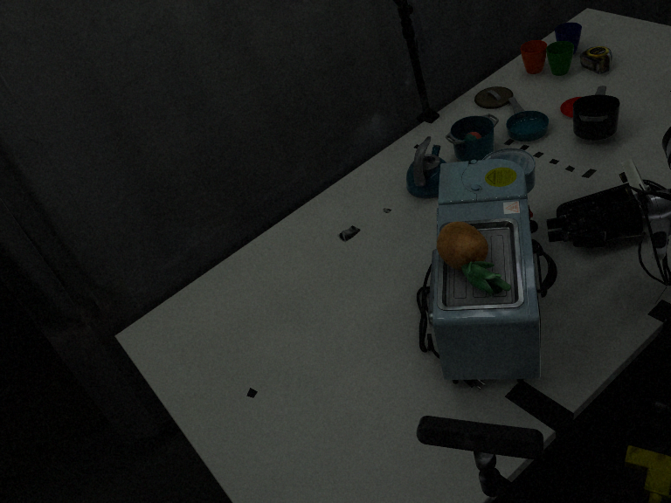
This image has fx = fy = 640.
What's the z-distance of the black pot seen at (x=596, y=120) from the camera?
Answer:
1.59 metres
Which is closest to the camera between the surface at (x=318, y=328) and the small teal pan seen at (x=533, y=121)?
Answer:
The surface at (x=318, y=328)
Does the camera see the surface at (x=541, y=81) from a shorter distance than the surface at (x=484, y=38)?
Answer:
Yes
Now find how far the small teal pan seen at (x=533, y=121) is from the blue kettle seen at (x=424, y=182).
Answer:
0.40 metres
